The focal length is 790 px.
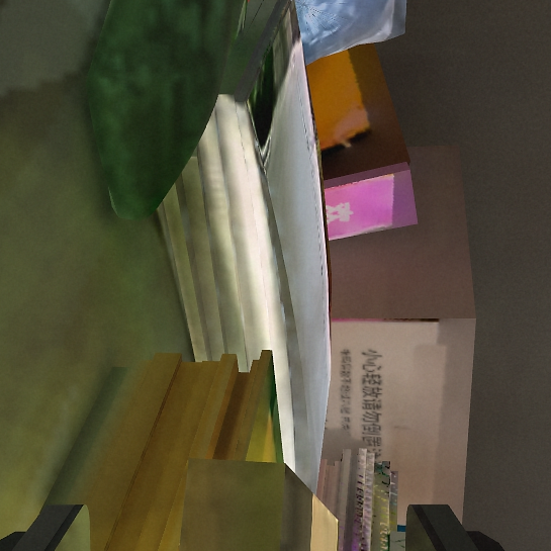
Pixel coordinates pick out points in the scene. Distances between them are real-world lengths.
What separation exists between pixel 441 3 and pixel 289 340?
3.334ft

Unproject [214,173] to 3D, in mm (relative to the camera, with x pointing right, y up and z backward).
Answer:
(-25, 42, -326)

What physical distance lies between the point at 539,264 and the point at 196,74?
134.4 cm

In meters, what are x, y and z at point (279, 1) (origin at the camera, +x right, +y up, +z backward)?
(0.002, 0.146, -0.426)

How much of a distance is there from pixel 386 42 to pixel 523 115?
0.264m

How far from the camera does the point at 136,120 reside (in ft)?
0.803

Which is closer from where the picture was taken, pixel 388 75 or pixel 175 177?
pixel 175 177

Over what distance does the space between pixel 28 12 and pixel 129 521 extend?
13.4cm

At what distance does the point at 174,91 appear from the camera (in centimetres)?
25.7

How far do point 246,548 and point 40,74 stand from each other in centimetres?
13.6

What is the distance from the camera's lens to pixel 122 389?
251 mm

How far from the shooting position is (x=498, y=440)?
1.782m

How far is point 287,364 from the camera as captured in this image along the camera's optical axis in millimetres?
391

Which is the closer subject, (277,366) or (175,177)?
(175,177)

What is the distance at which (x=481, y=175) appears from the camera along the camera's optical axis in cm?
141.7

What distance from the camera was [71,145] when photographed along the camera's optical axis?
0.230 metres

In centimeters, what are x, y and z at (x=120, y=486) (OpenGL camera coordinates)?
(-4.2, -5.7, -21.1)

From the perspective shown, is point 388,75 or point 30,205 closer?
point 30,205

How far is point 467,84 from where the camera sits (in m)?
1.327

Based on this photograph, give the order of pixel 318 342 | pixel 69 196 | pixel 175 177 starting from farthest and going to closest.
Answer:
pixel 318 342, pixel 175 177, pixel 69 196

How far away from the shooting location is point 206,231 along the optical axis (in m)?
0.336

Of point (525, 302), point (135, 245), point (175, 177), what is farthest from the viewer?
point (525, 302)

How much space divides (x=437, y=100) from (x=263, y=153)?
3.501 feet
